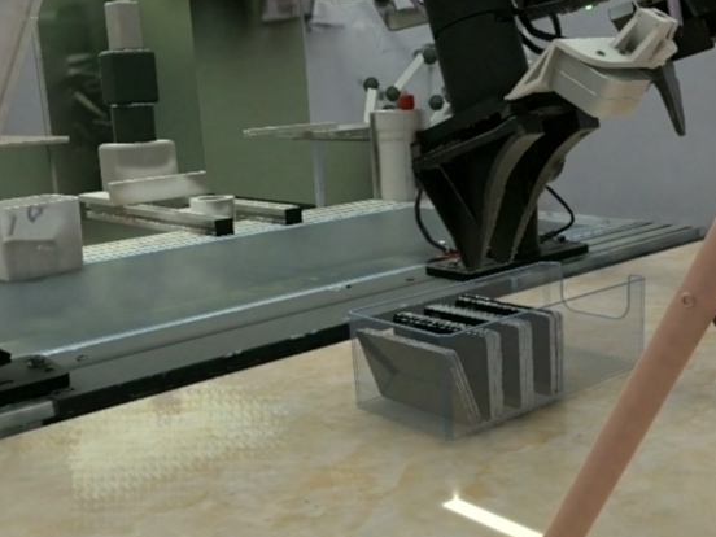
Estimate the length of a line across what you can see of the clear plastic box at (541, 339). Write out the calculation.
Actual size ≈ 20.9 cm
Endpoints: (355, 387), (644, 314)
Size in pixels = √((644 − 355)² + (387 − 314)²) = 298 px
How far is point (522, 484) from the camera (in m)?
0.480
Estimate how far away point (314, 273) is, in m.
1.026
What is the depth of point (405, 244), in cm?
116.9
